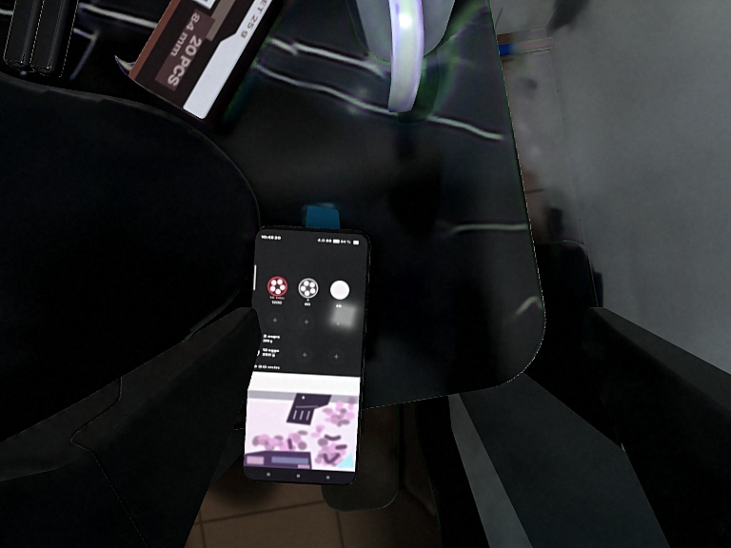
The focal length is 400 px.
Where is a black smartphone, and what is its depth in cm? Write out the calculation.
Location: (285, 411)
Edges: (300, 484), (313, 227)
Apparent size = √((313 - 300)² + (484 - 227)²) = 257 px
Physical size ≈ 16.2 cm
Distance from the camera = focal length · physical size / apparent size = 400 · 16.2 / 257 = 25.2 cm
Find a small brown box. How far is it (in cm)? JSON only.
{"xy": [183, 68], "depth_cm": 24.6}
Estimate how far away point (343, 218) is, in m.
0.26
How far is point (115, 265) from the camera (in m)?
0.25
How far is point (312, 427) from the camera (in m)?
0.25
